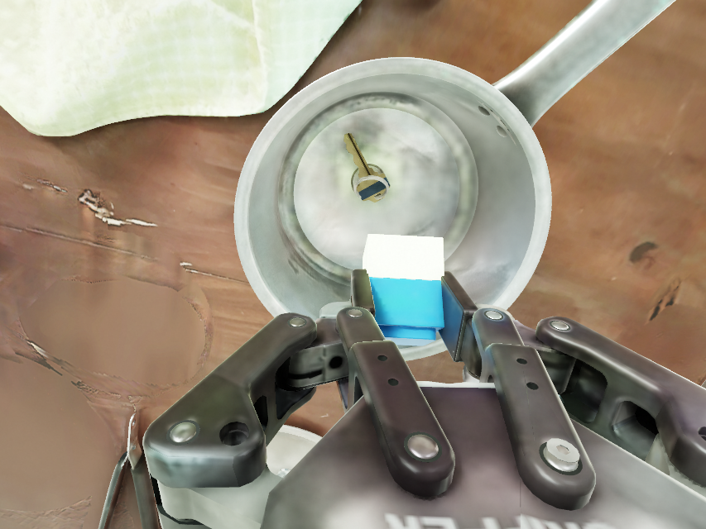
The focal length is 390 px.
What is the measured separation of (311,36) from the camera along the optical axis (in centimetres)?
21.9

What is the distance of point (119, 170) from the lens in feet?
0.83

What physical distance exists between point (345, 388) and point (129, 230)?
22.3cm

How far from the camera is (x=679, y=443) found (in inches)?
3.37

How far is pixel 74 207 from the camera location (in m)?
0.26

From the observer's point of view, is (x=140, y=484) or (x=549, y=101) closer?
(x=549, y=101)

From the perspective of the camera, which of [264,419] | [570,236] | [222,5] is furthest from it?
[570,236]

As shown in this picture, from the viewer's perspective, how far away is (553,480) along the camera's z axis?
6.9 cm

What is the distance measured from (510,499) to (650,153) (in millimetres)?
282

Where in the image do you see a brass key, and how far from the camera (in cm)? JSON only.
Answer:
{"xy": [373, 182], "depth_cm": 25.6}

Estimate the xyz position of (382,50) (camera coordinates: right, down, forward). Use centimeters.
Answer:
(1.7, -12.8, 23.5)

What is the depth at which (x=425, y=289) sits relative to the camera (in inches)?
6.29

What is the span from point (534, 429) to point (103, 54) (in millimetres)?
262

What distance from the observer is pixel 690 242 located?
0.961 ft

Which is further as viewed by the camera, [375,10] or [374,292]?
[375,10]

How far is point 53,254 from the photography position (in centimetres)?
27.5

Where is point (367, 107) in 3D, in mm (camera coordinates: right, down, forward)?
(9, -97, 242)

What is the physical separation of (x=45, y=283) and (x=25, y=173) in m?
0.08
